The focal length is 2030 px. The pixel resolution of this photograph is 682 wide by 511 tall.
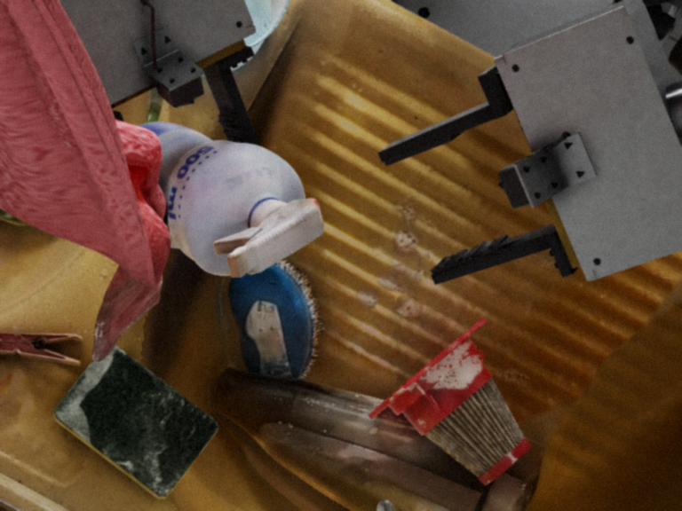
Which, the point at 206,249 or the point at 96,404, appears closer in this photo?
the point at 206,249

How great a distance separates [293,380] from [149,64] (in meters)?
0.357

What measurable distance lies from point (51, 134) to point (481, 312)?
0.656 meters

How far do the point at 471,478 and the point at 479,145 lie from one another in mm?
257

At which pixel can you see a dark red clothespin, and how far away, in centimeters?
(24,340), 145.4 centimeters

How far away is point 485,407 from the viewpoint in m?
1.528

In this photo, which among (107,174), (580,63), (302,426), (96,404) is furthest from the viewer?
(302,426)

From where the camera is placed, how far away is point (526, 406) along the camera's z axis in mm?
1617

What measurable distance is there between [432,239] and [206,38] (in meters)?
0.319

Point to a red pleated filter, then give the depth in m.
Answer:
(491, 437), 1.526 m

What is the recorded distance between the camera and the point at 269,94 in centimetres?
155.1

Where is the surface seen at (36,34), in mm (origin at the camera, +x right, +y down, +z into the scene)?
(-134, -97, 894)

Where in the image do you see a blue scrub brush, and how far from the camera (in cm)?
(272,350), 158.3 cm

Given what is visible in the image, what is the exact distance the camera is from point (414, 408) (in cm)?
153.2

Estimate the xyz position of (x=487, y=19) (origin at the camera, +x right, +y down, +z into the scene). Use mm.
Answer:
(154, -248, 2142)

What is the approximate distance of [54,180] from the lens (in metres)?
1.036

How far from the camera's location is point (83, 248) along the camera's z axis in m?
1.498

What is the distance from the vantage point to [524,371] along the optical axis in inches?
63.30

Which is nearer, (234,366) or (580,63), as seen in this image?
(580,63)

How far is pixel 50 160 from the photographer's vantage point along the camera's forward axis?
1.019m
